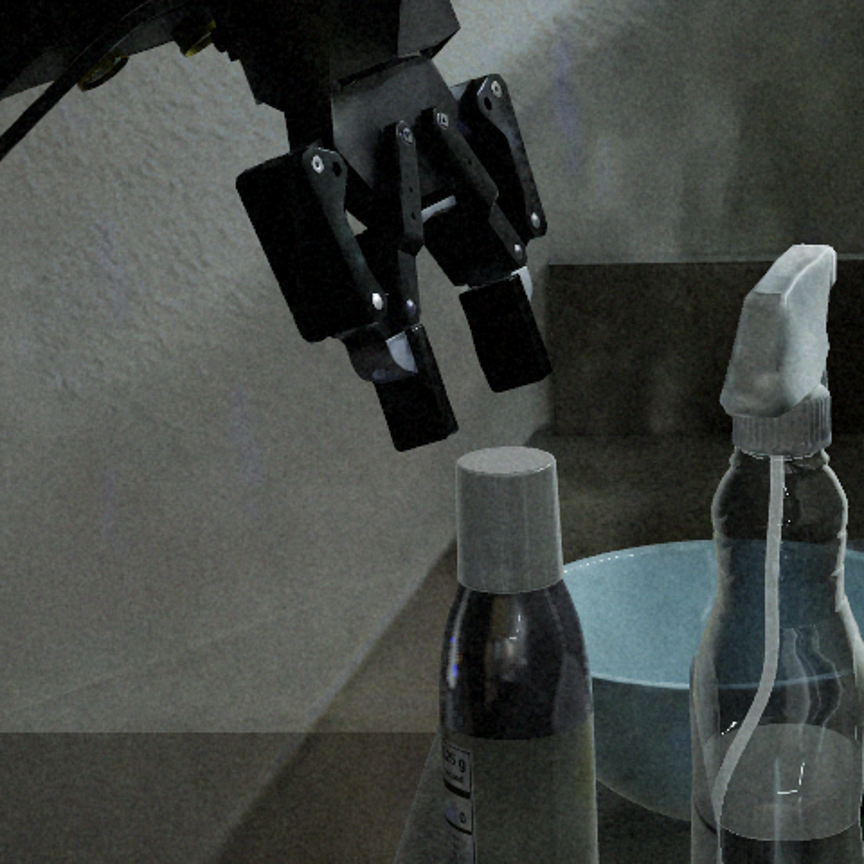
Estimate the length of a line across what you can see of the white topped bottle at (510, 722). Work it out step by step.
True span ≈ 5.2 cm
Edge pixels: (441, 725), (593, 720)
Apparent span = √((593 - 441)² + (725 - 720)²) = 152 px
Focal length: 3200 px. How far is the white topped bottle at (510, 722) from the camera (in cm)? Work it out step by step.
Distance = focal length × true span / apparent span = 3200 × 5.2 / 152 = 109.5 cm
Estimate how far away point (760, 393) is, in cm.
100.3
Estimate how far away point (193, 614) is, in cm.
192.5
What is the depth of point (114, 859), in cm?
197.4
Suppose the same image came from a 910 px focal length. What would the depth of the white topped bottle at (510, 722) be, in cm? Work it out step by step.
Distance = focal length × true span / apparent span = 910 × 5.2 / 152 = 31.1 cm
